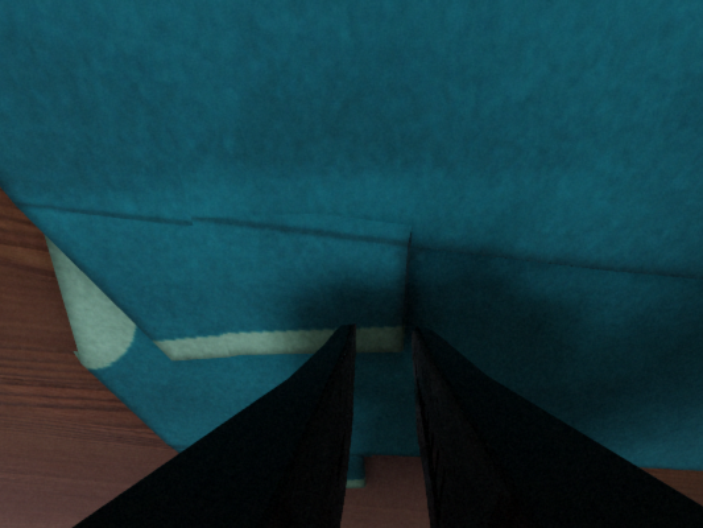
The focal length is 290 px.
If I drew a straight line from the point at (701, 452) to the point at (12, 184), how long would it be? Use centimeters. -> Taking depth into account, the point at (701, 452) and the point at (12, 184) are 35.8 centimeters apart.
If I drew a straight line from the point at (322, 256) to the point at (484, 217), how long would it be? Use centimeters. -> Taking depth into account, the point at (322, 256) and the point at (484, 217) are 5.3 centimeters apart.
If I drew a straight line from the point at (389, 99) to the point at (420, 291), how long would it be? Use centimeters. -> Taking depth into account, the point at (389, 99) and the point at (420, 291) are 6.6 centimeters apart.
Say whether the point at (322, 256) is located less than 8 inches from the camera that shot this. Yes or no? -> Yes.
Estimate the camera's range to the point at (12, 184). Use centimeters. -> The camera sees the point at (12, 184) at a depth of 9.3 centimeters.
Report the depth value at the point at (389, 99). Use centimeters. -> Measured from the camera, the point at (389, 99) is 7.0 centimeters away.
